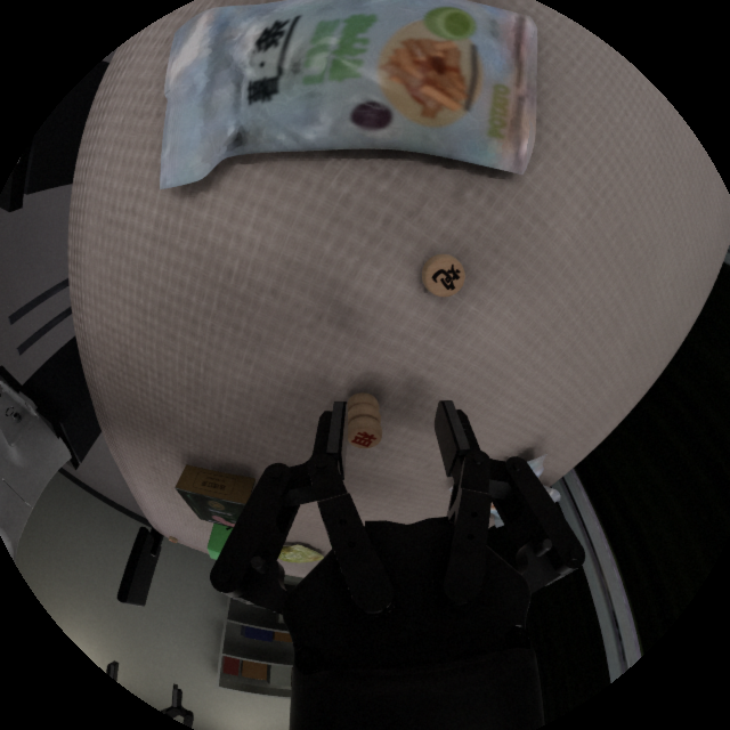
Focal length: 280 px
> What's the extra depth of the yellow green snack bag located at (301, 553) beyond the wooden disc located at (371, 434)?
217 millimetres.
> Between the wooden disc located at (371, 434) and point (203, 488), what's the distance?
210 millimetres.
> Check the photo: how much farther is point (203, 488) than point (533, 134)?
155 millimetres.
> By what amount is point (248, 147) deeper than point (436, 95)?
20 millimetres.
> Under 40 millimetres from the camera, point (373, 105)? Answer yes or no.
No.
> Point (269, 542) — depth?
85 millimetres.
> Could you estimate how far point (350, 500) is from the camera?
90 millimetres.
